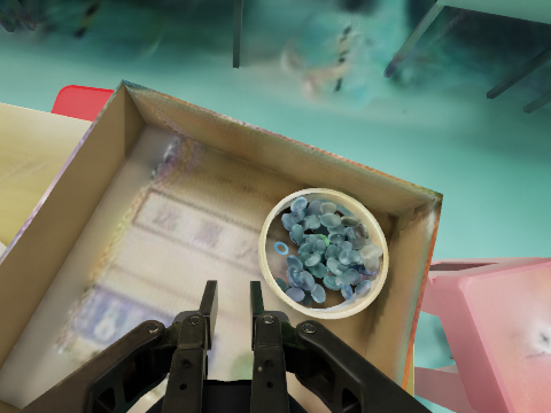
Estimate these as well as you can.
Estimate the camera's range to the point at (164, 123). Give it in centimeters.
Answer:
28.1 centimeters.
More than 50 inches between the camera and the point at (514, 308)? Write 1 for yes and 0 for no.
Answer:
0
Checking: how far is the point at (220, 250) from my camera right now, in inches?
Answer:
10.6 inches.
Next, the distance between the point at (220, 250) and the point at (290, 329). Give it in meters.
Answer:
0.157 meters.
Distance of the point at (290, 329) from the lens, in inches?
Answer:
5.0 inches.
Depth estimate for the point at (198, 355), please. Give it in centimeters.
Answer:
9.6 centimeters.
